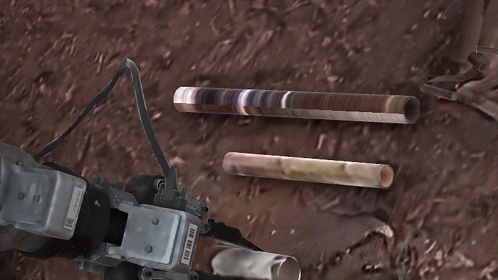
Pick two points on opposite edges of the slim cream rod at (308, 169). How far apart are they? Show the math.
True span ≈ 1.8 cm
Endpoints: (307, 181), (309, 158)
Apparent span = √((309 − 307)² + (181 − 158)²) = 23 px
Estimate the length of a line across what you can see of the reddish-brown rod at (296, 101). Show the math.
True span ≈ 2.2 cm
Endpoints: (296, 117), (297, 91)
Apparent span = √((297 − 296)² + (117 − 91)²) = 26 px
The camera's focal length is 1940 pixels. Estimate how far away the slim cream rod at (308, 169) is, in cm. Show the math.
Distance = focal length × true span ÷ apparent span = 1940 × 1.8 ÷ 23 = 151.8 cm
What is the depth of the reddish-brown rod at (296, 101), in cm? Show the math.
Distance = focal length × true span ÷ apparent span = 1940 × 2.2 ÷ 26 = 164.2 cm
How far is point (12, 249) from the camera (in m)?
1.74
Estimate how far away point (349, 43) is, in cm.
160.4
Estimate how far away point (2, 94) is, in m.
1.86
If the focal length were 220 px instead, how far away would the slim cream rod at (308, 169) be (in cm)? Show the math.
Distance = focal length × true span ÷ apparent span = 220 × 1.8 ÷ 23 = 17.2 cm
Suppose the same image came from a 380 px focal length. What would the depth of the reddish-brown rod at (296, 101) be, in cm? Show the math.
Distance = focal length × true span ÷ apparent span = 380 × 2.2 ÷ 26 = 32.2 cm
